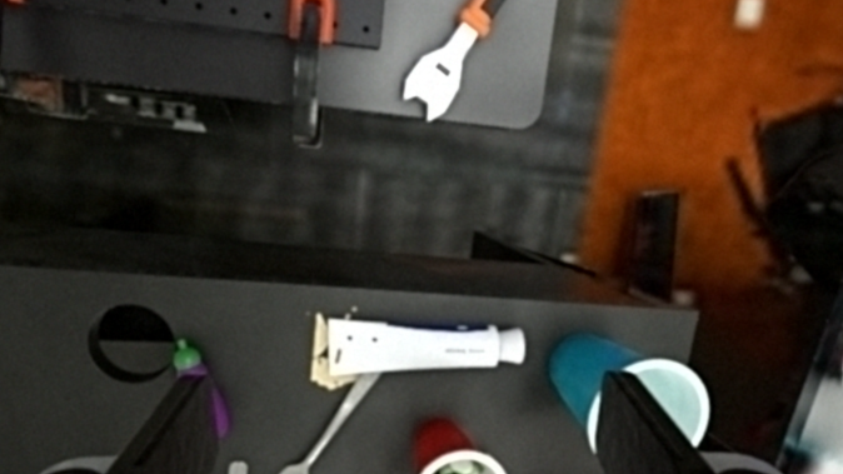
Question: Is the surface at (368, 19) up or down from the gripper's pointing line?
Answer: up

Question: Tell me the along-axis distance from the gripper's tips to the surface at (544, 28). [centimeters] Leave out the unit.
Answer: 39.6

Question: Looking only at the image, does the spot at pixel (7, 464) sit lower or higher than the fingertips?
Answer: lower

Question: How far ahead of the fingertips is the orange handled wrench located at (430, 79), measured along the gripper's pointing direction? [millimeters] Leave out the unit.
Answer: 367

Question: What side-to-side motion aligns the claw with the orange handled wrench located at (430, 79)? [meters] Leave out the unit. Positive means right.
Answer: 0.022

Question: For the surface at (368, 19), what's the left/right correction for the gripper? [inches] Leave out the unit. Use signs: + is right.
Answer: -1.1

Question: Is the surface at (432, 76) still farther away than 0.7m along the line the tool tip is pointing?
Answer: no

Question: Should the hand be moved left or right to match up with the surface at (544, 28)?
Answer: right

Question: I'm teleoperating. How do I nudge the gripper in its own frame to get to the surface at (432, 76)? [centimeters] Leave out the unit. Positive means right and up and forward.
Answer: [2.3, 7.6, 36.7]

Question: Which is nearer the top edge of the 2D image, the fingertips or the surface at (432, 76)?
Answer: the surface at (432, 76)

